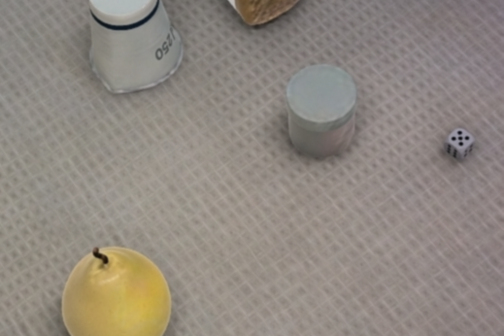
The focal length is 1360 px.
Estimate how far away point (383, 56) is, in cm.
105.4
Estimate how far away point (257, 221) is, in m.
0.996
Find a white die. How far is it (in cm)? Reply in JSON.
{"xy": [464, 141], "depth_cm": 99.0}
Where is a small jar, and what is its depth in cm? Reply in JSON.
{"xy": [300, 136], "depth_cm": 100.0}
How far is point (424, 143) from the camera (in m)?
1.011
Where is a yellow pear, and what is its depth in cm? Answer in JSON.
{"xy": [120, 322], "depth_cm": 90.0}
